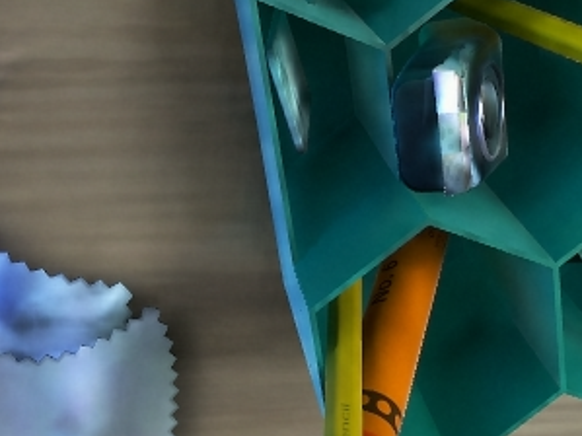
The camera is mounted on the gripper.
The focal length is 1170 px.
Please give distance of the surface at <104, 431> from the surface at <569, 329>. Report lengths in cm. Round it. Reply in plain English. Measured in 3D, the distance from the surface at <104, 431> to the surface at <569, 329> is 13 cm.
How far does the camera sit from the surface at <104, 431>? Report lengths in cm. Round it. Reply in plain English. The camera depth at the surface at <104, 431> is 32 cm.
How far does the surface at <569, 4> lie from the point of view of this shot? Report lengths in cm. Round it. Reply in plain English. The camera sees the surface at <569, 4> at a depth of 28 cm.
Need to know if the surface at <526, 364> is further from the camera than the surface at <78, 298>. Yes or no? no
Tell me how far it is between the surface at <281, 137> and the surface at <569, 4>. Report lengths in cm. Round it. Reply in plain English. The distance from the surface at <281, 137> to the surface at <569, 4> is 8 cm.
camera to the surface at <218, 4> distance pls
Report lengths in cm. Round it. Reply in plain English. The surface at <218, 4> is at a depth of 30 cm.
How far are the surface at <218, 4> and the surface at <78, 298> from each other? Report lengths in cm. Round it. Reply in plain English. The Euclidean distance from the surface at <218, 4> to the surface at <78, 298> measures 9 cm.
